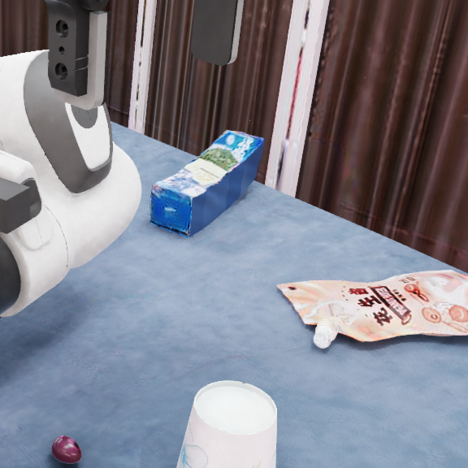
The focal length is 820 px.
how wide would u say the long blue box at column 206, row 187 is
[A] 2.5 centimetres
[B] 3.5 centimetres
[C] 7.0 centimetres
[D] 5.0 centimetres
C
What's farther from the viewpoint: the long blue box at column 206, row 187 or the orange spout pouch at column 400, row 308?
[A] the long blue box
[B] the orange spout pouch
A
